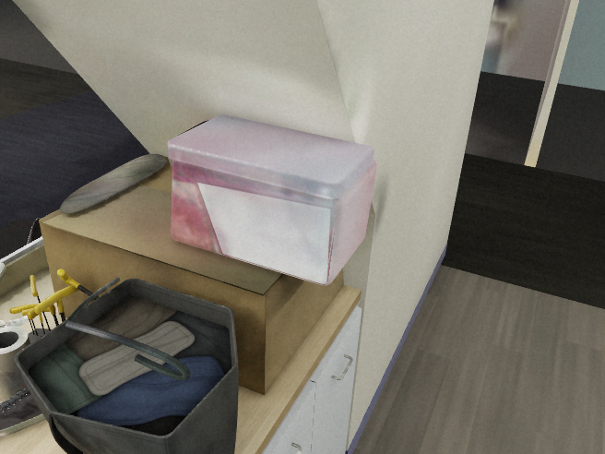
Input: Along the viewing direction, how far away is the dark grey fabric tote bag seen at (169,400)? I need it in m. Return JSON.
Output: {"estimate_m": 1.11}
Input: Is the pink white storage bin seen at (301,237) less than 2.1 metres out from the lens? Return JSON.
Output: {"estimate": true}
Input: If you measured straight from the dark grey fabric tote bag seen at (169,400) to the spot at pixel (406,411) with a ruler, what would you get? I need it in m. Return JSON.
Output: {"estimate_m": 1.70}
Input: the depth at the flat grey slab seen at (110,180)? I need it in m. Return JSON.
Output: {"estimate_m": 1.72}
Input: Quick one: depth of the spot at pixel (26,391)? I need it in m. Return JSON.
Output: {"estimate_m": 1.34}
